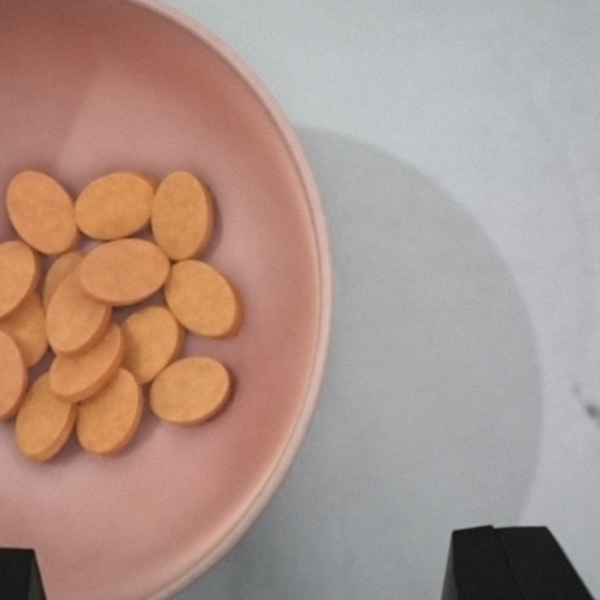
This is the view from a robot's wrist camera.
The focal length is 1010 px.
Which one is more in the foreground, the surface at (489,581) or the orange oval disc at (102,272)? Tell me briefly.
the surface at (489,581)
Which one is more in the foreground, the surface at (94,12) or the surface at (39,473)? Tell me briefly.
the surface at (94,12)
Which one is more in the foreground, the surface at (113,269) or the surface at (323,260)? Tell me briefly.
the surface at (323,260)
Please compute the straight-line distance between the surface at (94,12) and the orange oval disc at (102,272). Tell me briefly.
My estimate is 61 mm.
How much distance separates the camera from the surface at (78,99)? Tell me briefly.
Roughly 236 mm.
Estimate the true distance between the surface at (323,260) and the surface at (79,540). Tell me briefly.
~92 mm
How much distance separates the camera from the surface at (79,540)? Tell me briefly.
It's about 226 mm away.
